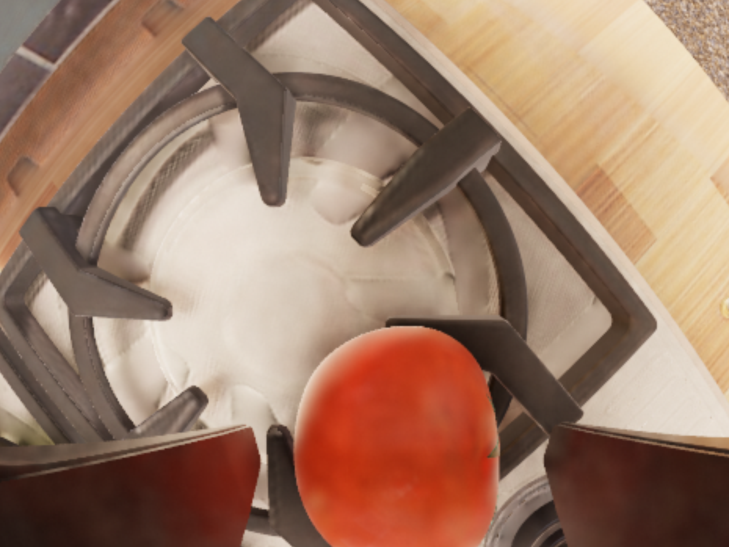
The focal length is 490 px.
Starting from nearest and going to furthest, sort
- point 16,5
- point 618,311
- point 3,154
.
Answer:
1. point 16,5
2. point 618,311
3. point 3,154

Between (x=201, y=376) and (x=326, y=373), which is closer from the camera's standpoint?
(x=326, y=373)

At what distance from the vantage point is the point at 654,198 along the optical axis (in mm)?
130

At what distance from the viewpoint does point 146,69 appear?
13.5 cm

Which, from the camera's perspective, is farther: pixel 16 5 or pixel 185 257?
pixel 185 257

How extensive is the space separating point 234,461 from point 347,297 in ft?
0.158

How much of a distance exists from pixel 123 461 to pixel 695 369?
0.467 feet

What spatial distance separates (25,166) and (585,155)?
0.180 meters

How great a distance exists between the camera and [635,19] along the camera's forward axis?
12.8 centimetres

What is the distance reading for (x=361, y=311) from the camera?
0.380ft

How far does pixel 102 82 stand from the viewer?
0.446ft

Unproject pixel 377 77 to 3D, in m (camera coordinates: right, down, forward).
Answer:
(0.003, -0.051, 0.120)

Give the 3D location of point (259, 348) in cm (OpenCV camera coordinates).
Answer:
(-2.5, 1.8, 11.6)

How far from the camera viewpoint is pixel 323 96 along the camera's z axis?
10.8 centimetres

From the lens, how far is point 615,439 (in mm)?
62

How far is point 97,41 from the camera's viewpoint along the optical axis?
136mm

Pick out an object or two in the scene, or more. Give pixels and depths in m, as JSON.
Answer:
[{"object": "red tomato", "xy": [424, 412], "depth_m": 0.081}]

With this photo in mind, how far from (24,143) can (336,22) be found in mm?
113
